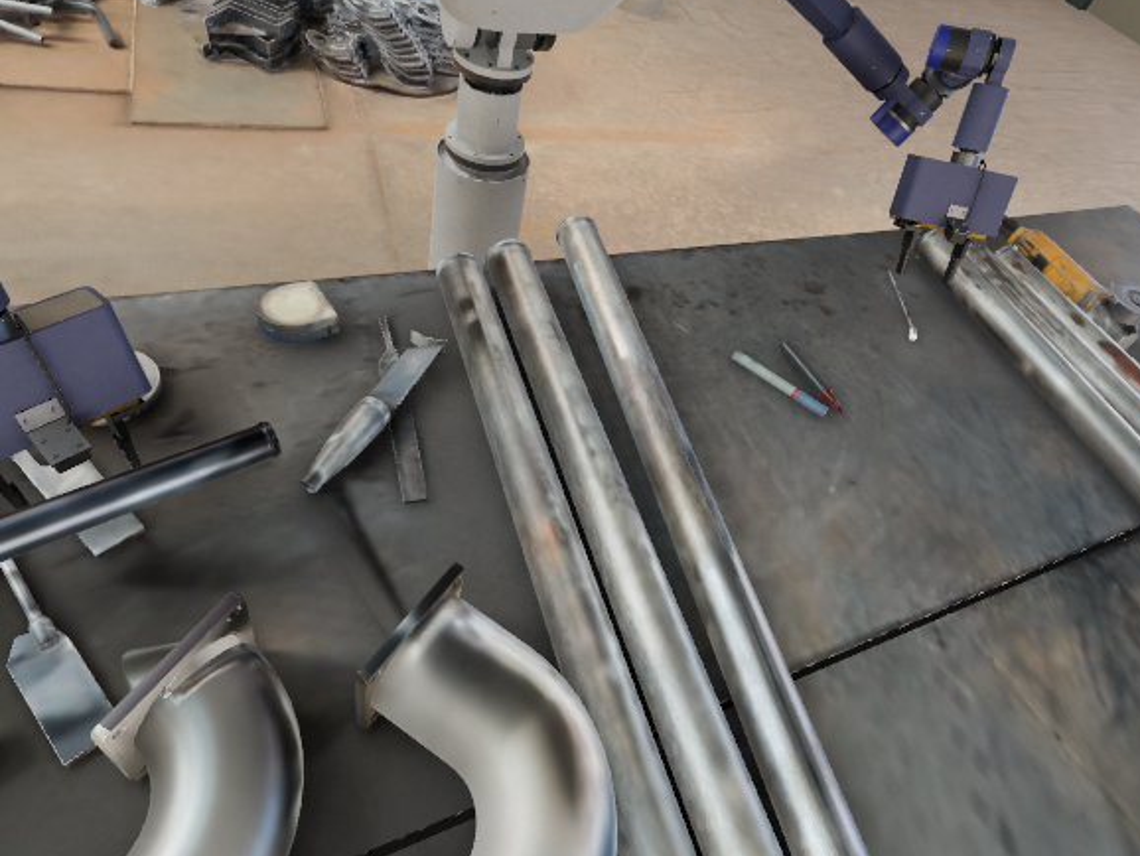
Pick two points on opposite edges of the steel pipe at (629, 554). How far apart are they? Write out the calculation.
Actual size ≈ 5.4 cm
Endpoints: (597, 568), (652, 545)
Apparent size = √((652 - 597)² + (568 - 545)²) = 60 px
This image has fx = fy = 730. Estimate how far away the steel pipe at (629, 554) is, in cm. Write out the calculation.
Distance = focal length × actual size / apparent size = 730 × 5.4 / 60 = 65.7 cm
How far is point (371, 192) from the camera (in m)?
2.408
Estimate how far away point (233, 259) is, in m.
2.068
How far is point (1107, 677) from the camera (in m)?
0.749
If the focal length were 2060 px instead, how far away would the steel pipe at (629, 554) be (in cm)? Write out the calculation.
Distance = focal length × actual size / apparent size = 2060 × 5.4 / 60 = 185.4 cm
